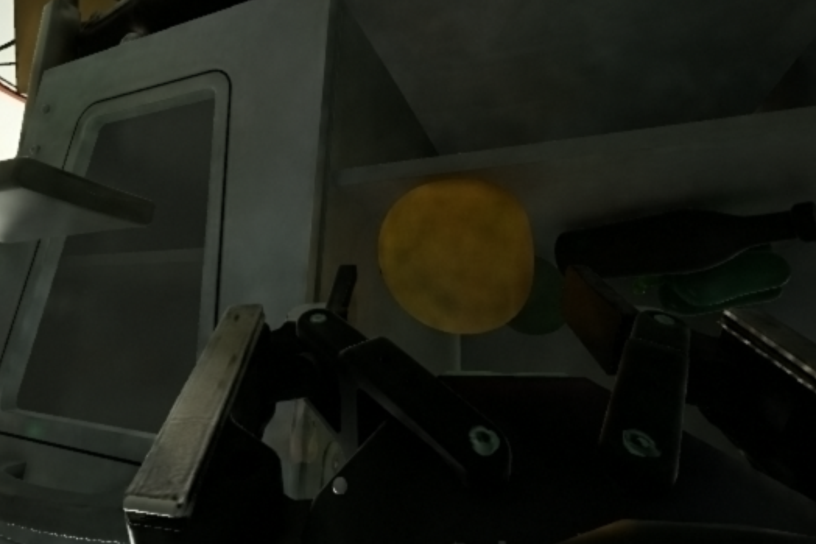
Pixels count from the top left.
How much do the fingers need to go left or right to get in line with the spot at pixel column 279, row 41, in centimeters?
left 8.5
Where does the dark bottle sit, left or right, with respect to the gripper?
right
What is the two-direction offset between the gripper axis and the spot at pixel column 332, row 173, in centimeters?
left 5.4 and up 3.2
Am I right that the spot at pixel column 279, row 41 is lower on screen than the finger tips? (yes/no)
No.
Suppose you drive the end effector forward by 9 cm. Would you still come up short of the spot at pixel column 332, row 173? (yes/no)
No.
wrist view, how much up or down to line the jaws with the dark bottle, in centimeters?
up 0.8
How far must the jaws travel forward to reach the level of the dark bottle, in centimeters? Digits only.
2.7
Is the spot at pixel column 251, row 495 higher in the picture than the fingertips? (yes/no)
No.
